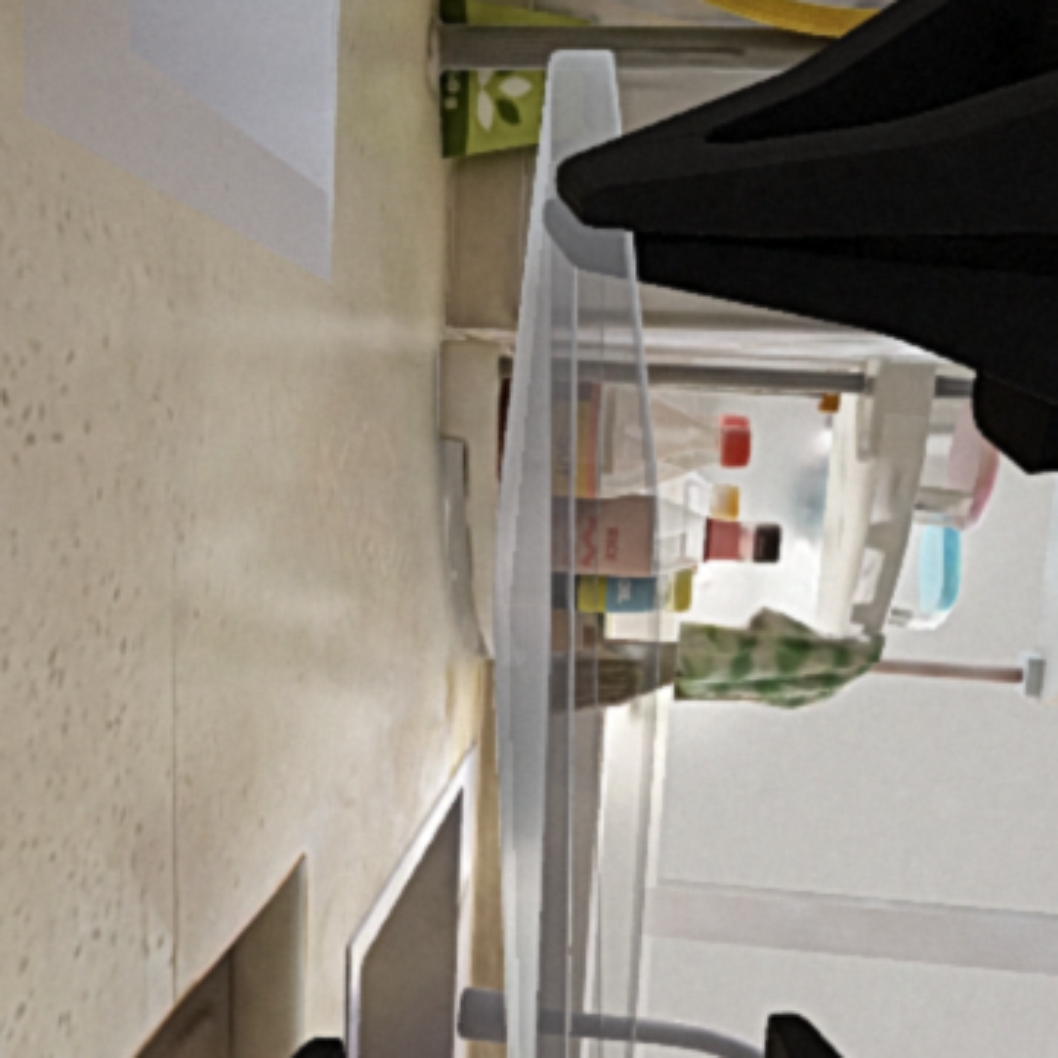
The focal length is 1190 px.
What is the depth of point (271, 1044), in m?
0.616
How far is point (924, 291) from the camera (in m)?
0.119
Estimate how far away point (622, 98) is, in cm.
82.2
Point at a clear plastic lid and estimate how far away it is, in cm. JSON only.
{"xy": [578, 499], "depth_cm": 7.5}
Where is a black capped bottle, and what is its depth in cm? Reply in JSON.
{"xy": [687, 537], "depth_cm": 91.1}
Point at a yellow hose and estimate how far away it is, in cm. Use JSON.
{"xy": [839, 19], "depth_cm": 69.5}
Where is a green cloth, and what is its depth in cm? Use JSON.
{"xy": [769, 646], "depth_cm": 93.5}
